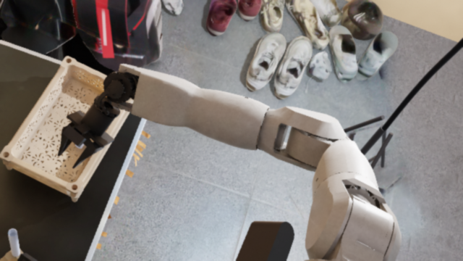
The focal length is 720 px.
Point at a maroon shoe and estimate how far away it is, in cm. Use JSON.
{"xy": [223, 8], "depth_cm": 294.0}
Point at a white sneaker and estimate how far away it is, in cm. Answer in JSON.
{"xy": [297, 65], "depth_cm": 287.5}
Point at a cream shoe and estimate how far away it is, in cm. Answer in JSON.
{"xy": [309, 22], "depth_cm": 303.4}
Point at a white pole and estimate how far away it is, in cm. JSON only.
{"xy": [17, 251], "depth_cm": 156.6}
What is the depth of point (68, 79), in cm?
183.6
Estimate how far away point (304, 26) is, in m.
3.023
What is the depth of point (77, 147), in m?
1.756
